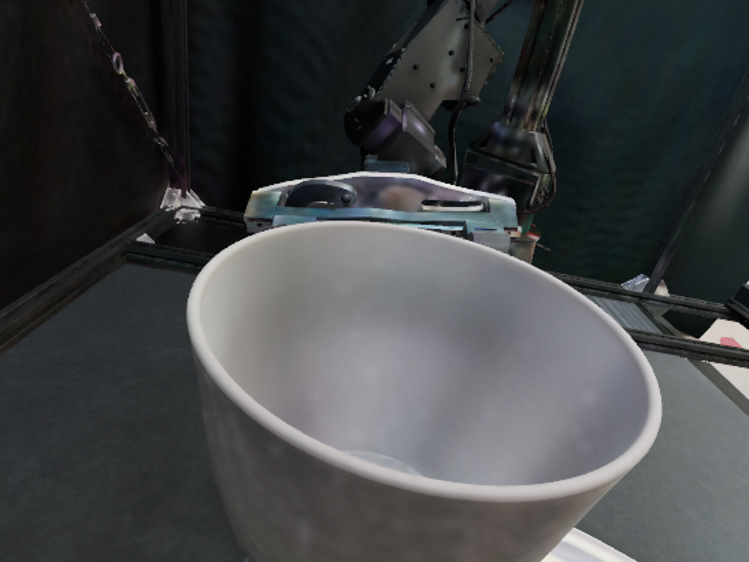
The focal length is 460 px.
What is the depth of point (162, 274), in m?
0.53
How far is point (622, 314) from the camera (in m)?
0.69
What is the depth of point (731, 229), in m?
0.79
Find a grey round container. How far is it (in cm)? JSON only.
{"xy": [430, 350], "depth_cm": 20.1}
